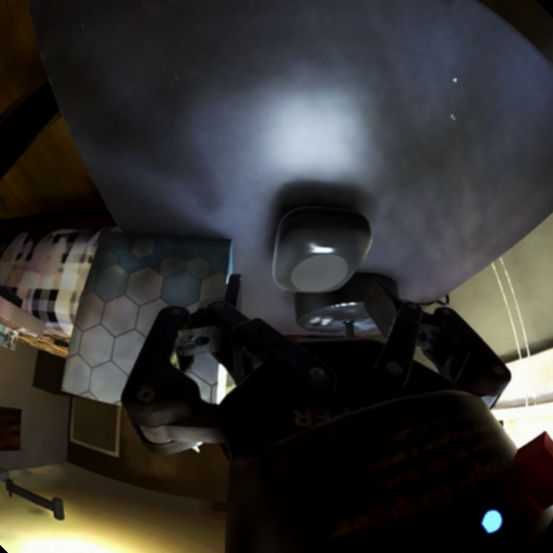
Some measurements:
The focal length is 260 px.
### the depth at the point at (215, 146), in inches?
4.7 inches

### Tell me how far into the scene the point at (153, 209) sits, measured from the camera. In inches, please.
6.3 inches

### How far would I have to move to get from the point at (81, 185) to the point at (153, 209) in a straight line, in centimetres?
116.6 centimetres

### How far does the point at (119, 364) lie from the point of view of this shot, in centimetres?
14.0 centimetres

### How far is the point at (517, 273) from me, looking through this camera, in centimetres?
26.7 centimetres

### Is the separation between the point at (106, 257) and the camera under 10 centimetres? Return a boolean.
false

